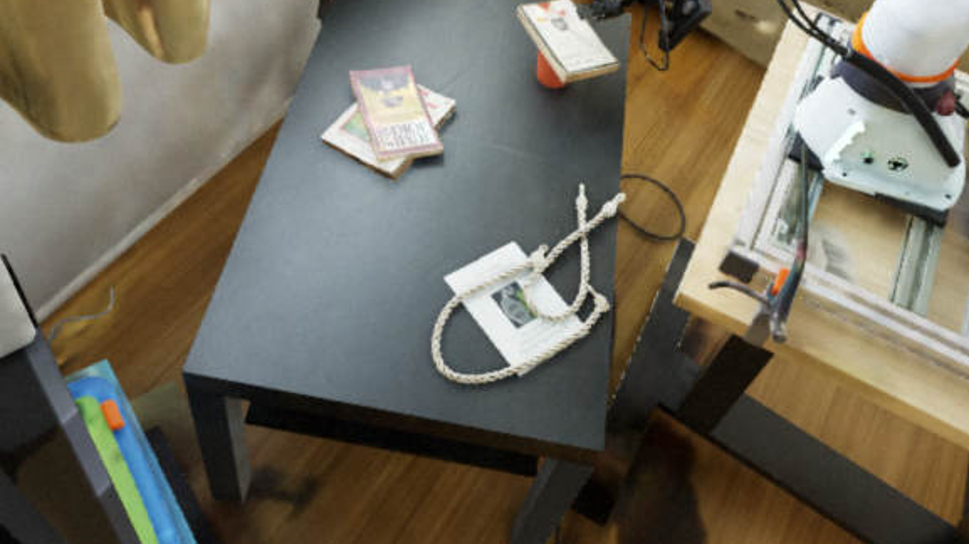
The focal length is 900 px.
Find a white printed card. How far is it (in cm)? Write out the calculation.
Location: (511, 324)
Edge pixels: (498, 282), (548, 347)
Size in the image = sqrt((548 - 498)^2 + (347 - 282)^2) = 82 px
Actual size: about 12.2 cm
Depth = focal length * actual size / size in the image = 900 * 12.2 / 82 = 133.9 cm
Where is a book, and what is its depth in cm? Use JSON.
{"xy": [341, 140], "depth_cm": 140.3}
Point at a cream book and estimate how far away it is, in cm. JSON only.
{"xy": [576, 56], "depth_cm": 148.8}
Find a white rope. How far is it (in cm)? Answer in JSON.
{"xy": [504, 274], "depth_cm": 129.7}
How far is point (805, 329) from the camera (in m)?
1.015
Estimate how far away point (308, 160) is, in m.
1.381
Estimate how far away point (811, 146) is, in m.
1.125
